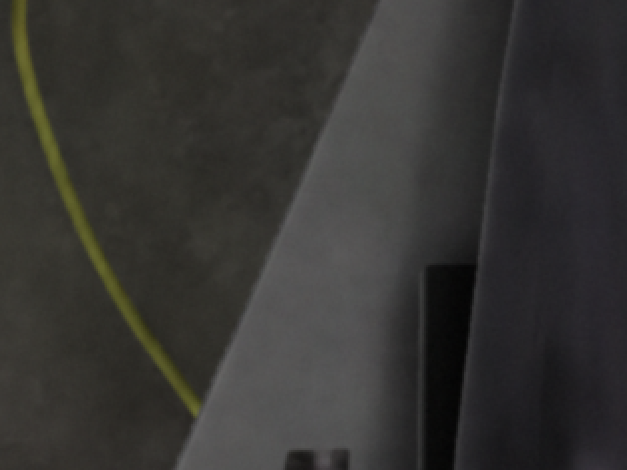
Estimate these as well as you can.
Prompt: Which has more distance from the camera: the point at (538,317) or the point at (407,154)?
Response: It would be the point at (407,154).

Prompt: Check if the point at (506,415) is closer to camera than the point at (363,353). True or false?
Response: True

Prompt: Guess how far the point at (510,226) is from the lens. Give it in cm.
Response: Somewhere near 19.2 cm.

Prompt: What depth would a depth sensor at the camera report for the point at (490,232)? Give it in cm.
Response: Somewhere near 19.7 cm.

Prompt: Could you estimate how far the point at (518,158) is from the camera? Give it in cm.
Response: Depth: 19.4 cm.

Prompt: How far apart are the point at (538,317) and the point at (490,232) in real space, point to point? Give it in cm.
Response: 1.9 cm or so.

